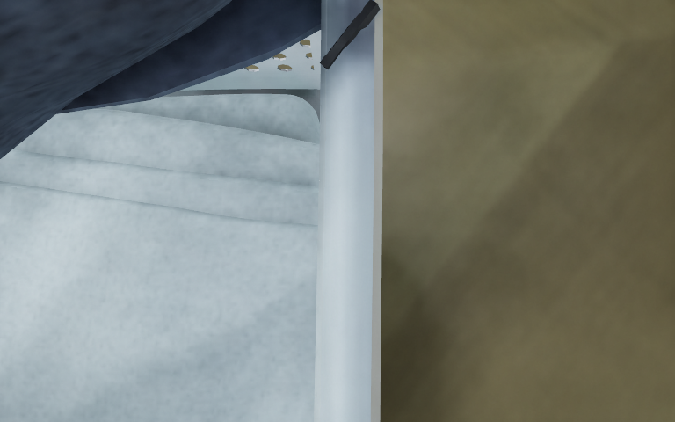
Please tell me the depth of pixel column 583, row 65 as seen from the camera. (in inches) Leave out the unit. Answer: 16.1
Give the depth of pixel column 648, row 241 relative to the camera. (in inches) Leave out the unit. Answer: 15.2
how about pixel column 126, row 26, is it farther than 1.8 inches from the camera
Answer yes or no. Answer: Yes
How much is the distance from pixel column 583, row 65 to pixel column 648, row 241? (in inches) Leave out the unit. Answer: 4.1
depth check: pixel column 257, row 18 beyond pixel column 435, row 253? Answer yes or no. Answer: No
